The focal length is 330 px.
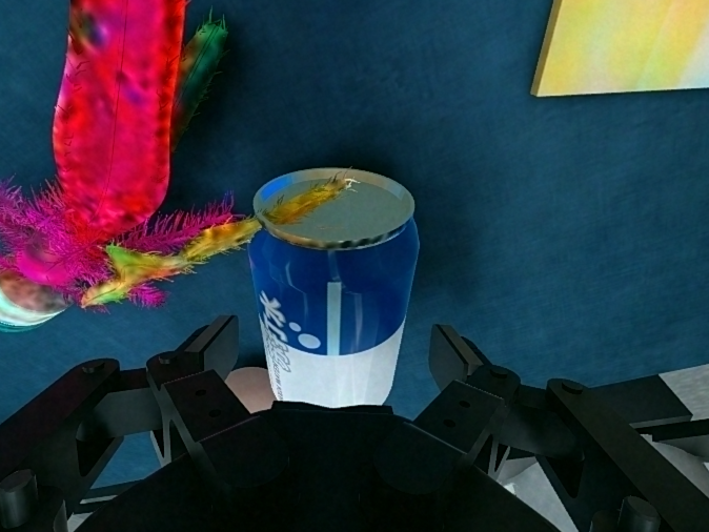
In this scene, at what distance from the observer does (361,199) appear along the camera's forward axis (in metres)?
0.127

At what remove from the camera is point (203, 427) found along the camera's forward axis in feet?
0.215

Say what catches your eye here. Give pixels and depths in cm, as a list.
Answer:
- colourful feather shuttlecock (123, 131): 9.6 cm

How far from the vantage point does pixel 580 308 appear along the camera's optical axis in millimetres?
202

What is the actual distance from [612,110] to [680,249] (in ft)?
0.304

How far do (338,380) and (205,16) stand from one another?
142 mm

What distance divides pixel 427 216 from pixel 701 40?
0.107 m

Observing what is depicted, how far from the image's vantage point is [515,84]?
0.127 meters

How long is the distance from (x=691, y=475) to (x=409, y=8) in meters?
0.384

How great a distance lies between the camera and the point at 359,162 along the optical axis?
14.4 cm

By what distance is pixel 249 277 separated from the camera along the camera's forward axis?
0.602 ft

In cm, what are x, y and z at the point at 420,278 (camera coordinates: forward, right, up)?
(18.6, 3.6, -0.6)

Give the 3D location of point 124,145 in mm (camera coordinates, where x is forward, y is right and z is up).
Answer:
(100, -74, 39)

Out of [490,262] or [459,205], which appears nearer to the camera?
[459,205]

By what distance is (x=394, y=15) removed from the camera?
0.112 metres

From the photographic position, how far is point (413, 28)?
115 millimetres

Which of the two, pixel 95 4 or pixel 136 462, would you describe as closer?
pixel 95 4
